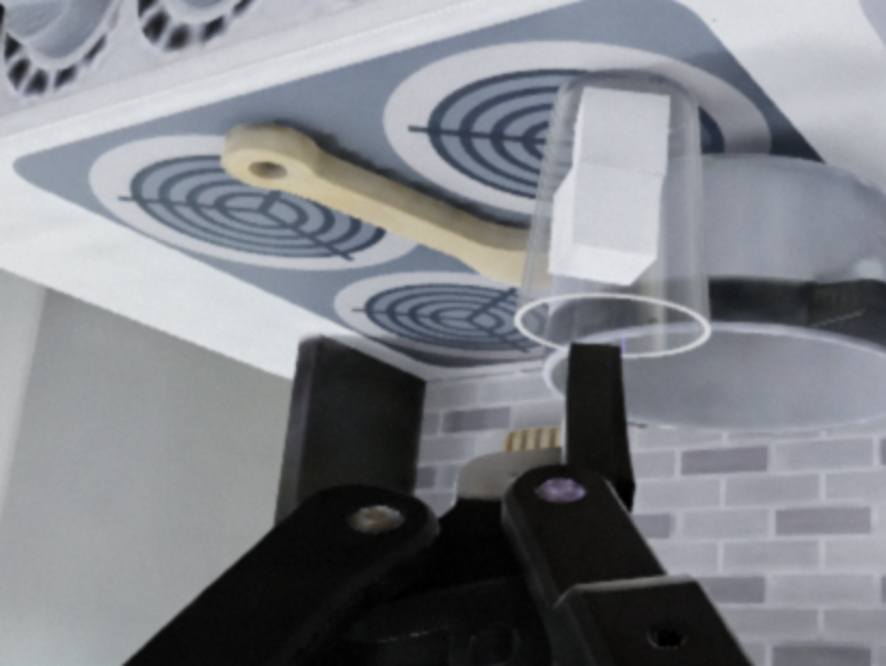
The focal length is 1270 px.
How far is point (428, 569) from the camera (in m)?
0.12
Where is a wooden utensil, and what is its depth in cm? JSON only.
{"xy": [348, 187], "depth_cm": 40.9}
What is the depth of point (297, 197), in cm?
44.3
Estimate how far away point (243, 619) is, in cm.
10.3
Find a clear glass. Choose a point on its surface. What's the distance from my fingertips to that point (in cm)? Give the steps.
Where the fingertips would meet: at (776, 413), depth ≈ 17.3 cm
Clear glass: at (640, 215), depth ≈ 32.5 cm
Forward = object depth - fingertip depth = 32.5 - 17.3 = 15.2 cm
Right of the fingertips ≈ -0.9 cm
Down from the fingertips ≈ -4.5 cm
Total distance = √(forward² + right² + down²) = √(15.2² + (-0.9)² + (-4.5)²) = 15.9 cm
